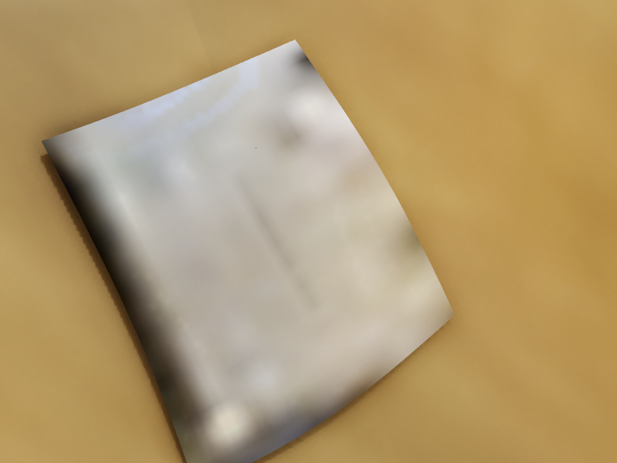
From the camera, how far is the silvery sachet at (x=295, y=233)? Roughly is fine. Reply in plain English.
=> That's 0.33 m.
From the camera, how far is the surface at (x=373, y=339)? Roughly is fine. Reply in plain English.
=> That's 0.34 m.
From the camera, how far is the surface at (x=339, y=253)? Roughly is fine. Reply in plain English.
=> That's 0.34 m.
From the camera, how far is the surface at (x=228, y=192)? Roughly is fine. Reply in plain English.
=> That's 0.33 m.
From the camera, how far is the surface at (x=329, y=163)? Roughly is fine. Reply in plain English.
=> That's 0.34 m.
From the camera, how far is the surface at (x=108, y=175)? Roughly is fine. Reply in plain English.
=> That's 0.32 m.
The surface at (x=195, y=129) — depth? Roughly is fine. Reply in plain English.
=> Approximately 0.33 m.
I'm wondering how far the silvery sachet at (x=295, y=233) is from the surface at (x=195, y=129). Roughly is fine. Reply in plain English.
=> Looks like 0.04 m.
